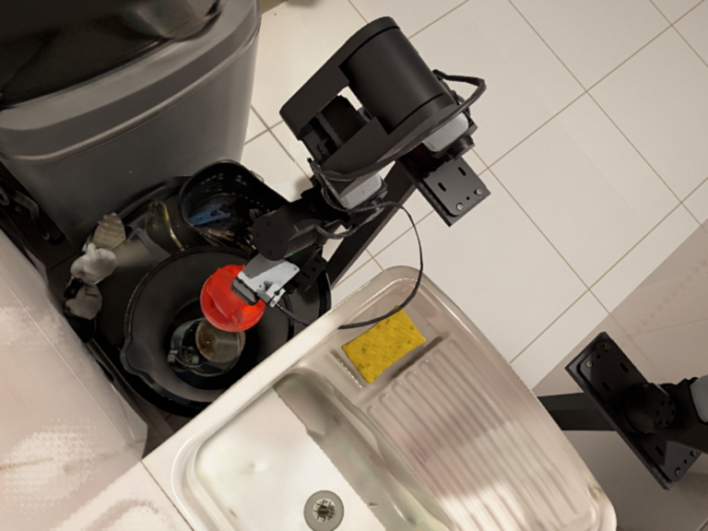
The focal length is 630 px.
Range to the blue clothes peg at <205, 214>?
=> About 1.273 metres.
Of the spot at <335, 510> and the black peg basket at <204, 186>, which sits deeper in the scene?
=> The black peg basket at <204, 186>.
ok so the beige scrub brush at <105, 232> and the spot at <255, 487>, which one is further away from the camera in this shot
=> The beige scrub brush at <105, 232>.
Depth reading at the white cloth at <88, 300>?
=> About 1.102 metres.
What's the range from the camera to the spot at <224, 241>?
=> About 1.278 metres.
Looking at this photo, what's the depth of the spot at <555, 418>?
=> About 1.033 metres.
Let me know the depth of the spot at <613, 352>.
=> About 0.865 metres.
